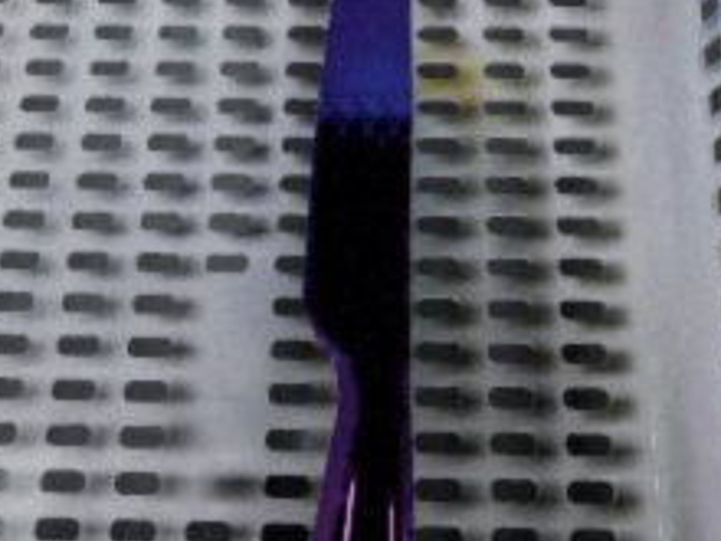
> Out of the surface at (316,165) and the surface at (175,14), which one is the farther away?
That would be the surface at (175,14).
> Estimate depth: the dark purple knife at pixel (352,145). Roughly is fine.
Estimated at 15 cm.
> what is distance of the surface at (650,145) to the camera
Roughly is fine.
Roughly 16 cm.
> Depth to the surface at (4,345), please. Roughly is fine.
The camera is 16 cm from the surface at (4,345).
> Is the surface at (152,44) or is the surface at (706,418) the farther one from the camera?
The surface at (152,44) is more distant.
> So is the surface at (401,145) further from the camera than 9 cm, would you say? True or false?
true
